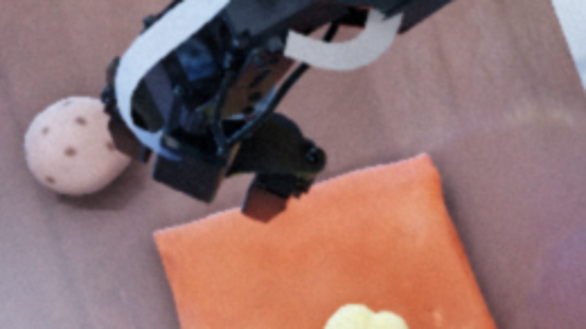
I wonder if point 386,98 is further away from the camera than point 206,149.
A. Yes
B. No
A. Yes
Give me the range from the camera to point 449,206.
A. 2036 millimetres
B. 8815 millimetres
C. 979 millimetres
D. 4237 millimetres
C. 979 millimetres
Between point 16,269 and point 397,253, what's the distance?
A. 418 millimetres
B. 897 millimetres
C. 91 millimetres
D. 195 millimetres
D. 195 millimetres
What's the depth of point 397,253 in this frame?
A. 950 millimetres
B. 1824 millimetres
A. 950 millimetres
How far is point 75,271 from me, looking through this camera?
A. 678 millimetres
B. 970 millimetres
C. 1386 millimetres
B. 970 millimetres
Depth estimate for point 566,102, please.
A. 1002 millimetres
B. 632 millimetres
A. 1002 millimetres
What's the distance to point 16,269 from the camera position?
A. 463 millimetres
B. 971 millimetres
C. 2039 millimetres
D. 4280 millimetres
B. 971 millimetres
